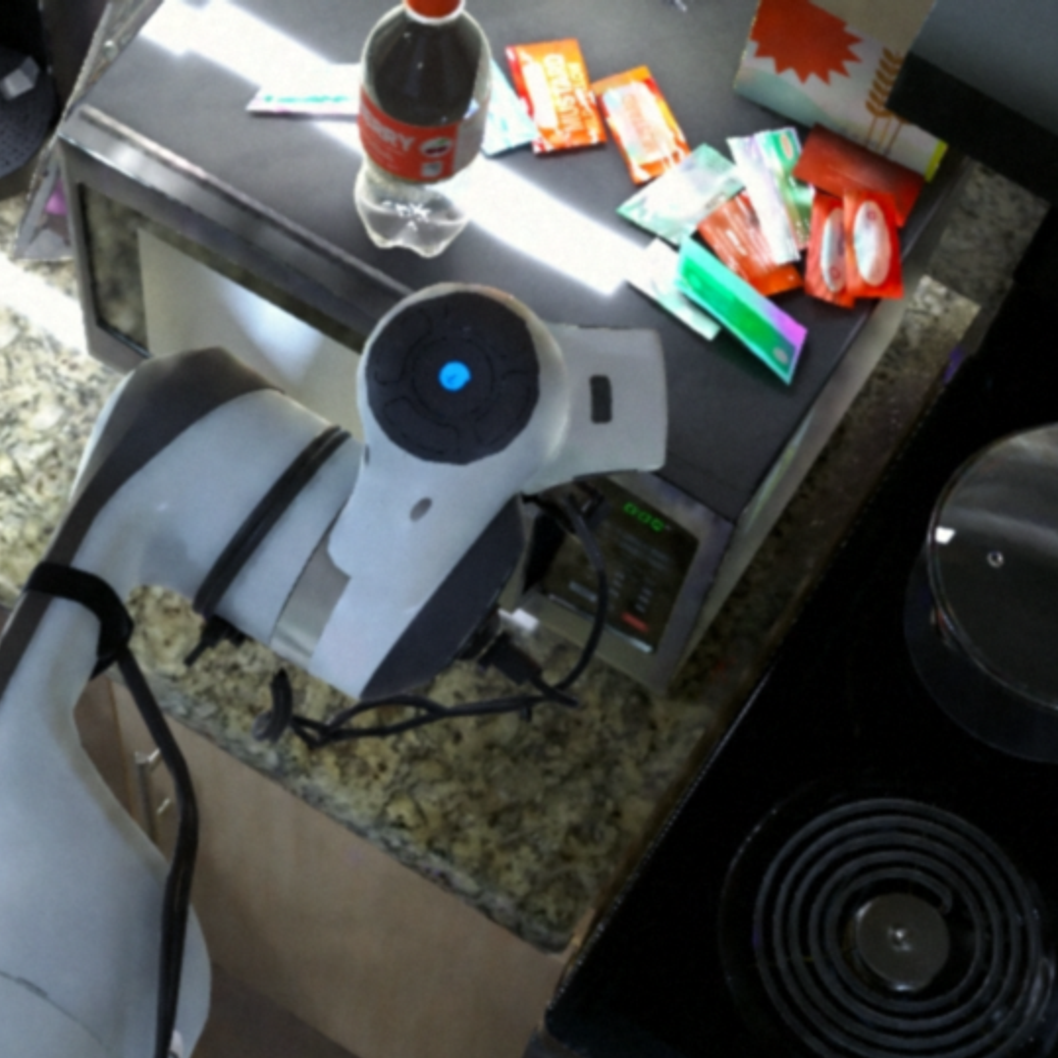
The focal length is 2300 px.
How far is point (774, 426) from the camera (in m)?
1.342
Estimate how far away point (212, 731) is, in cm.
157.5
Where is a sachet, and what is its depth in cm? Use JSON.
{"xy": [846, 165], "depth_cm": 140.1}
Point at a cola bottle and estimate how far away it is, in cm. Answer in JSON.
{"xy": [434, 65], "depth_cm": 121.0}
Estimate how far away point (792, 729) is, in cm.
152.7
